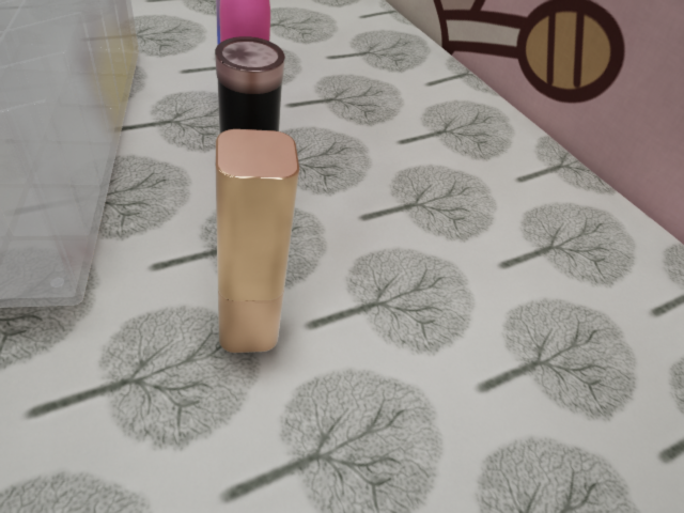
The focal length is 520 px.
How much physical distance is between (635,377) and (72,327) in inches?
7.84

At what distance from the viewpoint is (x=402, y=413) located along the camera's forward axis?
169mm

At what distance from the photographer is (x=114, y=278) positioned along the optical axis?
189mm

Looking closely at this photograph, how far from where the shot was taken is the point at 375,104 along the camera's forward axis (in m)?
0.292

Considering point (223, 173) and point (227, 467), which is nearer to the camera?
point (223, 173)

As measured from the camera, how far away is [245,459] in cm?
15.3

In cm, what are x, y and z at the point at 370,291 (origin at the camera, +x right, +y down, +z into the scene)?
(1.1, 1.3, 20.1)

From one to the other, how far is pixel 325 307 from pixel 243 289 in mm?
50

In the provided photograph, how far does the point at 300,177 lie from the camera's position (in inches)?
9.45

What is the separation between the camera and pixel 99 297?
0.599ft

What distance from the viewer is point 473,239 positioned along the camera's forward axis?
9.01 inches

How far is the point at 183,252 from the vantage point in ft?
0.660

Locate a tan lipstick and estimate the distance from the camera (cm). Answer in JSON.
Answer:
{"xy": [242, 335], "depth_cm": 16.6}

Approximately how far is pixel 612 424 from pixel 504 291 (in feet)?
0.199

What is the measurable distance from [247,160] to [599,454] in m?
0.144

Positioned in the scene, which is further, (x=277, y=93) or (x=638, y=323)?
(x=638, y=323)

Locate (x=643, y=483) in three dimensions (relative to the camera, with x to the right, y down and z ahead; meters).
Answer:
(0.095, 0.072, 0.165)

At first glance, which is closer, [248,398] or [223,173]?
[223,173]
